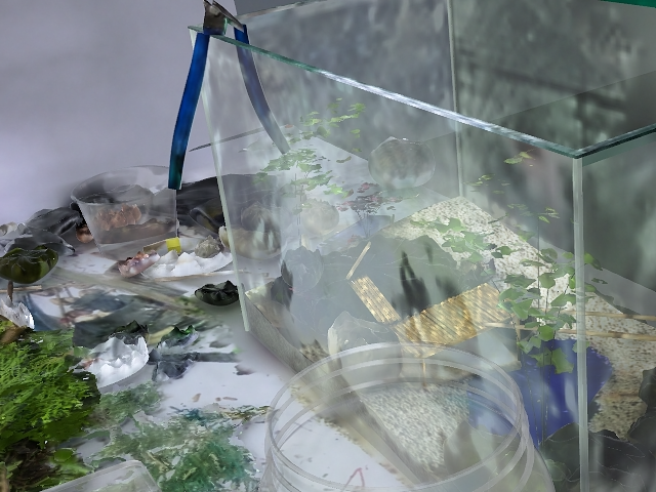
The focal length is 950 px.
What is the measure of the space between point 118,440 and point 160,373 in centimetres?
8.8

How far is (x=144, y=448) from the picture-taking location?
691 mm

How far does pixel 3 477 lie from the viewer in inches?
25.34

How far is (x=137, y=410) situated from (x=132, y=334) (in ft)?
0.406

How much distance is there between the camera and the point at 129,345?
2.687ft

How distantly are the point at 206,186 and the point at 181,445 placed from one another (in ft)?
1.688

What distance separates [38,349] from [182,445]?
0.150m

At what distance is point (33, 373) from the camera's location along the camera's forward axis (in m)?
0.719

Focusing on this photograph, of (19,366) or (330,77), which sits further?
(19,366)

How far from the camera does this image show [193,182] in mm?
1173

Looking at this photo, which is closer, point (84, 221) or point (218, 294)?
point (218, 294)

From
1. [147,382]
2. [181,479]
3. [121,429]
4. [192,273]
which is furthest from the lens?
[192,273]

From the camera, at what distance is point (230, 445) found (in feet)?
2.227

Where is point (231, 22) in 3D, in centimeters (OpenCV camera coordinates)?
(-7.0, -16.1, 68.5)

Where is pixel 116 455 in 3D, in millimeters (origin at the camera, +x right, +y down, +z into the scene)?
(-153, 151, 687)

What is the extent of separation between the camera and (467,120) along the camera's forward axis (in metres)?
0.439

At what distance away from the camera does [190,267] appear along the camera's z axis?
0.954 meters
